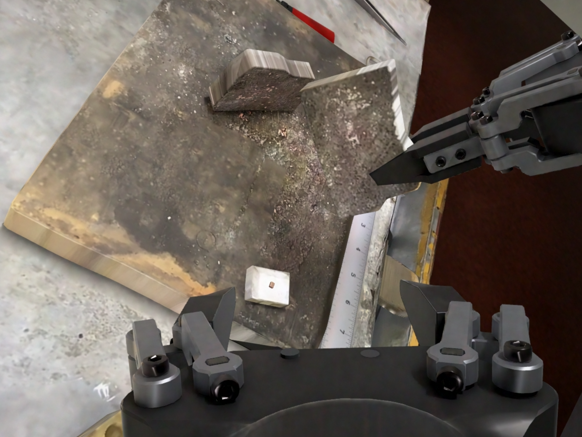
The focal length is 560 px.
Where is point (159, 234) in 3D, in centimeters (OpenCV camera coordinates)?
(-8.2, 1.0, 34.7)

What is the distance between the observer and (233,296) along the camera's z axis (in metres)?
0.226

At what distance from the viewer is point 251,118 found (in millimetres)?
427

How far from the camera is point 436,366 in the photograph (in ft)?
0.387

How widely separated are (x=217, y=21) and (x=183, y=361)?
34.8 cm

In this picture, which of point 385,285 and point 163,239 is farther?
point 385,285

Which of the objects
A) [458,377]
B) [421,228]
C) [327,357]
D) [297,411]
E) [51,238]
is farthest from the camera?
[421,228]

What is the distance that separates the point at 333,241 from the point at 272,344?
0.323ft

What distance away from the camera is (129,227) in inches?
13.31

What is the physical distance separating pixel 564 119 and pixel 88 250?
25.5 centimetres

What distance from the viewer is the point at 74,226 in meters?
0.320

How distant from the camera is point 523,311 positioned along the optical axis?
0.145 meters

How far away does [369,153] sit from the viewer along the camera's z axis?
0.295 meters

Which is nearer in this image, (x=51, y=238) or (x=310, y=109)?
(x=310, y=109)

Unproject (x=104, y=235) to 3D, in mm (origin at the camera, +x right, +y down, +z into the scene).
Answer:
(-109, 10, 328)

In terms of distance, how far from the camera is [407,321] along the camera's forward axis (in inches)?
26.88

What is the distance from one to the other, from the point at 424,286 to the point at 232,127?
249mm

